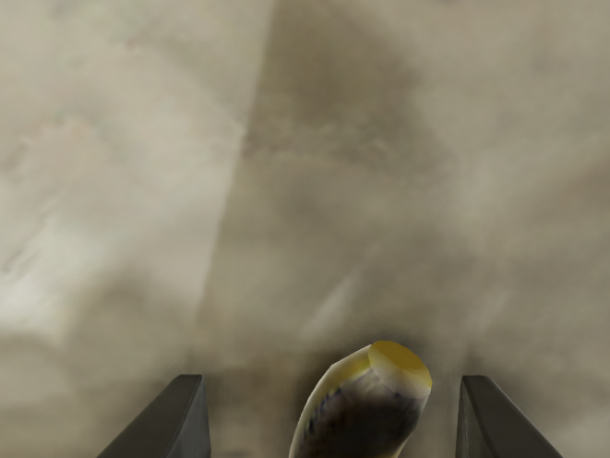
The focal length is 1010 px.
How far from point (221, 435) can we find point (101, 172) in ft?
0.138

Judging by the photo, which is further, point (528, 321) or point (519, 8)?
point (528, 321)

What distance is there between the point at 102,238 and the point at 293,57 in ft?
0.098

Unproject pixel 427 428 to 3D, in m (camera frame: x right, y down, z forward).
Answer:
(0.015, 0.024, 0.124)

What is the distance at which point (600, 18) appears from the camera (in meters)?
0.084

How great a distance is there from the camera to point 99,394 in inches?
4.73

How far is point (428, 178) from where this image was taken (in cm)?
9.6

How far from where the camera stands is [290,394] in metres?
0.119

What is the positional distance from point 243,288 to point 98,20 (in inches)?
1.32

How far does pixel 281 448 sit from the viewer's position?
0.414 feet

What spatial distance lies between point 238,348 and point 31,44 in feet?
0.139

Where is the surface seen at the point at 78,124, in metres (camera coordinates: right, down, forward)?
(-0.021, -0.010, 0.094)

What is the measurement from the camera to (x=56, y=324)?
0.369ft

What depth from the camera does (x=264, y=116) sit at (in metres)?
0.093

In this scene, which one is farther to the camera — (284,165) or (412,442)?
(412,442)

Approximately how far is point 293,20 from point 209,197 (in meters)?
0.022

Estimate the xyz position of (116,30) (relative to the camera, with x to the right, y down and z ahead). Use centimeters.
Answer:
(-1.7, -1.7, 8.8)

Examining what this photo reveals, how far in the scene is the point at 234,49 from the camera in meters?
0.088

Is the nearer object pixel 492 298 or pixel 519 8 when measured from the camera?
pixel 519 8

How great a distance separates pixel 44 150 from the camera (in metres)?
0.096

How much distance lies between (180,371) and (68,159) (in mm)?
32
